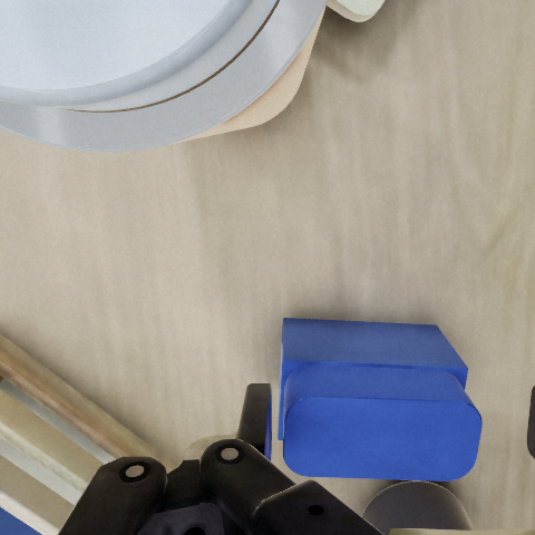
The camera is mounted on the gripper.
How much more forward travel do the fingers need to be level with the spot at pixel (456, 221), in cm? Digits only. 4.4
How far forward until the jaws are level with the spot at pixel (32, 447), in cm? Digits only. 0.9
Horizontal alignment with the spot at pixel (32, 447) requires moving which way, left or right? left
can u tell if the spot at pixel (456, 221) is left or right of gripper right
